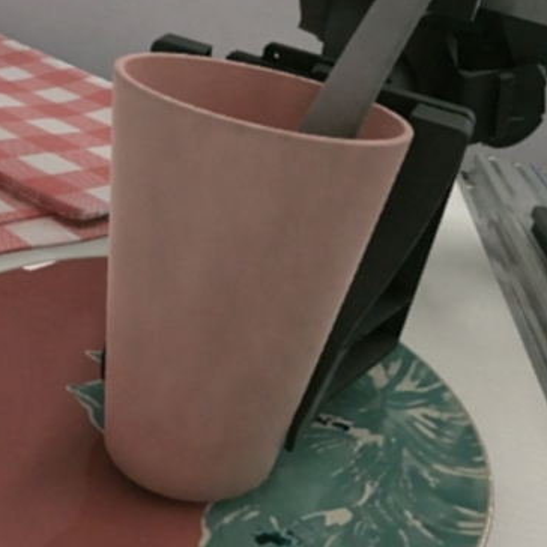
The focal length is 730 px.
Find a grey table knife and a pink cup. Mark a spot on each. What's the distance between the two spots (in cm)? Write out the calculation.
Grey table knife: at (386, 38), depth ≈ 19.4 cm
Pink cup: at (217, 179), depth ≈ 17.8 cm
Offset across the image ≈ 5.9 cm
Depth offset = 19.4 − 17.8 = 1.6 cm
Straight-line distance = √(offset across the image² + depth offset²) = √(5.9² + 1.6²) = 6.1 cm
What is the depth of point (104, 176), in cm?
48.0
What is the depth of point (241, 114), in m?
0.25
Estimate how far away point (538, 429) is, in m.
0.33
